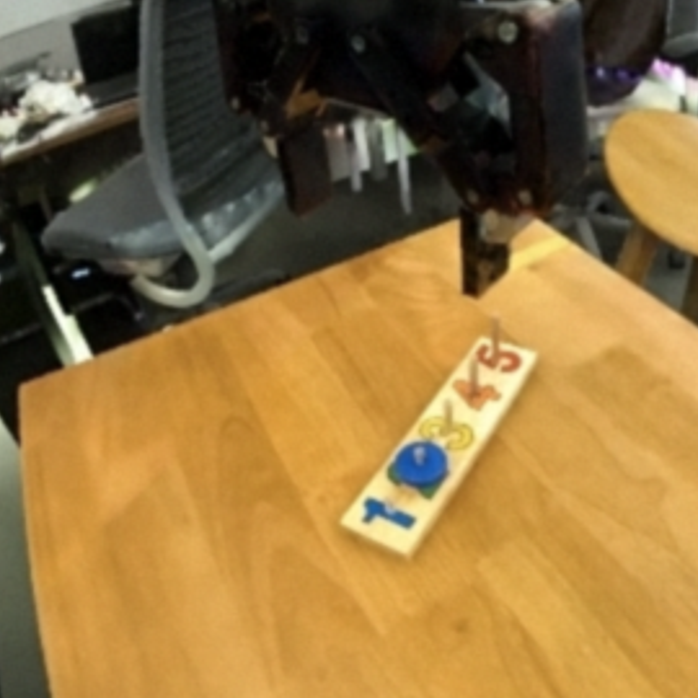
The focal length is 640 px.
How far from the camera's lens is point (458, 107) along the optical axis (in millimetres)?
179

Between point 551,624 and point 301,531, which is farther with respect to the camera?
point 301,531

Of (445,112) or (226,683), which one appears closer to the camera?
(445,112)

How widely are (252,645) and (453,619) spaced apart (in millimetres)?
127

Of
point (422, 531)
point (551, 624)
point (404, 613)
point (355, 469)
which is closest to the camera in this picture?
point (551, 624)

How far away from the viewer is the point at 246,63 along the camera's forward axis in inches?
9.47

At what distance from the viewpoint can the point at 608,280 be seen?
59.6 centimetres

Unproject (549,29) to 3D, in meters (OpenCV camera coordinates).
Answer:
(0.049, -0.078, 0.138)

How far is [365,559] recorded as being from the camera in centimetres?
41.8

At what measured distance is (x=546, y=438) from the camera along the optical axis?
0.468 meters

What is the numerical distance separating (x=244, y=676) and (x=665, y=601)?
264mm

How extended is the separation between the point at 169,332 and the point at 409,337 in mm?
248

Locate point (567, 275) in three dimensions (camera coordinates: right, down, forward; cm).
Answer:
(22.0, -7.1, 61.4)

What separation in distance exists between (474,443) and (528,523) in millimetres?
75

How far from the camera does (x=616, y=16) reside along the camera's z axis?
1.201m

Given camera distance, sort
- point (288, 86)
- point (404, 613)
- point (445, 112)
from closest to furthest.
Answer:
point (445, 112) < point (288, 86) < point (404, 613)

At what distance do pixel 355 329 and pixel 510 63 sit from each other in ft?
1.518

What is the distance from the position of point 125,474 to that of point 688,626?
0.429 metres

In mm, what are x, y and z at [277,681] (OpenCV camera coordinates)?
(-47, 206, 359)

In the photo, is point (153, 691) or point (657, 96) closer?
point (153, 691)

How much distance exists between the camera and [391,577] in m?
0.404

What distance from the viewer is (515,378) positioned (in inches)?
19.86

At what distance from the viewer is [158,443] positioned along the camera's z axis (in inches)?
20.74
